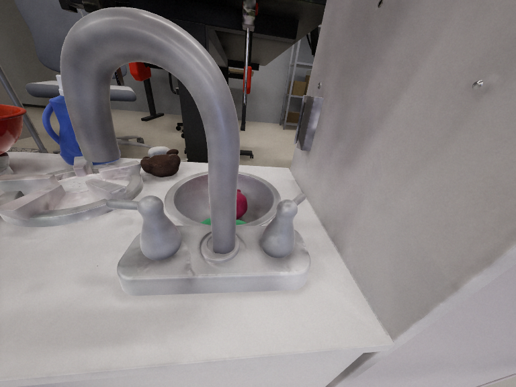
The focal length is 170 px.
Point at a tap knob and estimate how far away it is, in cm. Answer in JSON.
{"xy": [271, 238], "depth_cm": 14.1}
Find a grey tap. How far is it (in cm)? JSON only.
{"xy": [82, 89], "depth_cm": 8.9}
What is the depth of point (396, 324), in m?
0.118
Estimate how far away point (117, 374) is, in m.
0.098
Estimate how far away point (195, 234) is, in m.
0.161
